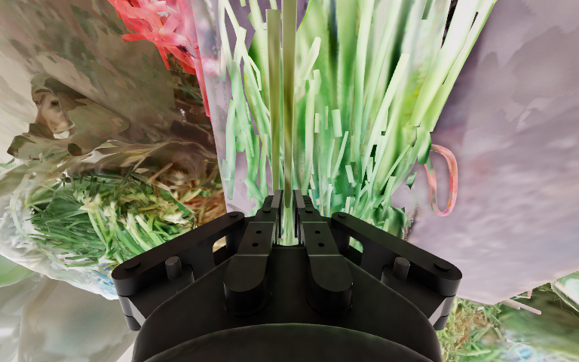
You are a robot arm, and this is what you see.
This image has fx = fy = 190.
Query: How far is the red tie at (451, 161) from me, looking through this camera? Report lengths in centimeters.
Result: The red tie at (451, 161) sits about 16.6cm away.
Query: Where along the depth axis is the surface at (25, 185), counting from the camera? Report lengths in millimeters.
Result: Roughly 415mm.
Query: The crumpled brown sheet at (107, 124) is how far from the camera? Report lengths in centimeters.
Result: The camera is 51.3cm from the crumpled brown sheet at (107, 124).
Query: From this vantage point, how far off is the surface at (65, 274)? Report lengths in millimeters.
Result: Roughly 531mm from the viewpoint.
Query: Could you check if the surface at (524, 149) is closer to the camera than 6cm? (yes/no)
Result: No
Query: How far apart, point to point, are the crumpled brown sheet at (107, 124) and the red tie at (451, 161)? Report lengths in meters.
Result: About 0.722m.
